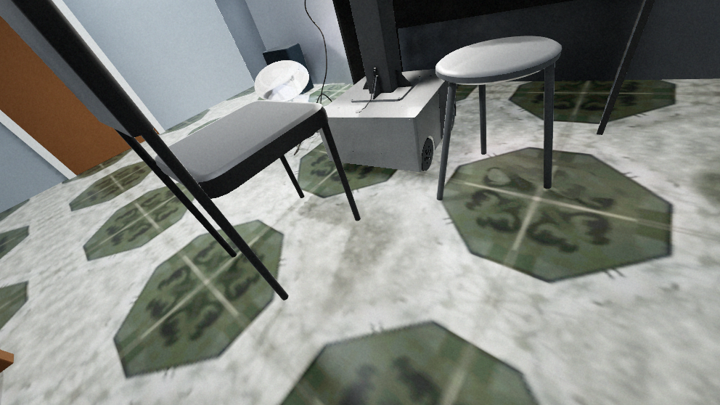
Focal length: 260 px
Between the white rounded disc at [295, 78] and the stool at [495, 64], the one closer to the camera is the stool.
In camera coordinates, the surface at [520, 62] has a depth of 661mm.
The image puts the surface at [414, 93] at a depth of 1084mm.
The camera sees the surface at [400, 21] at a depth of 1758mm.
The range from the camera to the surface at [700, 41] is 1130mm.
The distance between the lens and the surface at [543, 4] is 1291mm.
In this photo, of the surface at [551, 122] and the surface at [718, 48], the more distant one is the surface at [718, 48].
